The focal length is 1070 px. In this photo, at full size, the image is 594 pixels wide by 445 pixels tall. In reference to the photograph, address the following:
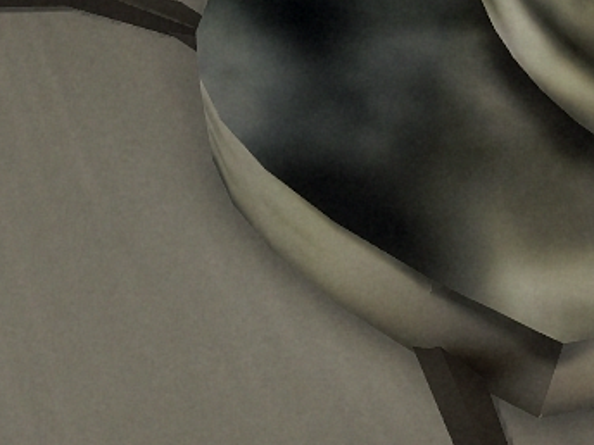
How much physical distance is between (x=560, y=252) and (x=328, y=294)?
39 millimetres

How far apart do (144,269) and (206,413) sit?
0.097 ft

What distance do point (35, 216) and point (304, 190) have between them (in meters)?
0.054

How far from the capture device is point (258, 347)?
0.564 ft

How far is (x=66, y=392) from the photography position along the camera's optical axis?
167 mm

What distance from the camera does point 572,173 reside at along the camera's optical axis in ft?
0.541

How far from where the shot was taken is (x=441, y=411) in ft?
0.534

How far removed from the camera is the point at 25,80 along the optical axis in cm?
20.8

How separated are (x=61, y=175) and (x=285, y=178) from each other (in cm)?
5.1

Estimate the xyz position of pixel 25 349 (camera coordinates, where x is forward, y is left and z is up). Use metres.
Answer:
(0.172, 0.044, -0.021)

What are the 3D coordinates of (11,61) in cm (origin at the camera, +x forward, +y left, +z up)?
(21.2, 5.7, 3.2)

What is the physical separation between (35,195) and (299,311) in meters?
0.053

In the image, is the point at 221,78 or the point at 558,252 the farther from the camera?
the point at 221,78

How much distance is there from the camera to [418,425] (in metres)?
0.164

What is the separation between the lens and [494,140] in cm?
16.9

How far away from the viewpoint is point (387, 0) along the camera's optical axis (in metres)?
0.190

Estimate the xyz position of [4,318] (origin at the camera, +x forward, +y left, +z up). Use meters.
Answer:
(0.175, 0.049, -0.016)

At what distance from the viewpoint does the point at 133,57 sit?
0.695ft

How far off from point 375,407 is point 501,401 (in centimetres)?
1.9
